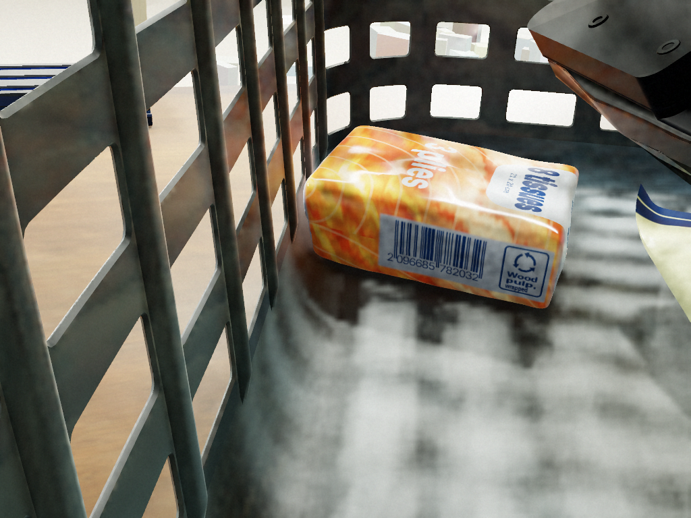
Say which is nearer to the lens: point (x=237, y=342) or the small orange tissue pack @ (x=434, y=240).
Between point (x=237, y=342) and the small orange tissue pack @ (x=434, y=240), the one closer to the camera is point (x=237, y=342).
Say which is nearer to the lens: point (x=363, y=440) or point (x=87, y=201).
Between point (x=363, y=440) and point (x=87, y=201), the one closer to the camera is point (x=363, y=440).
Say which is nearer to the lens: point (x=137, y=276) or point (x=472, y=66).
Between point (x=137, y=276) and point (x=472, y=66), the one closer to the camera is point (x=137, y=276).
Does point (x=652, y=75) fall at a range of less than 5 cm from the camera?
no
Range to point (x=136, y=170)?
Point (x=136, y=170) has a depth from the camera of 10 cm.
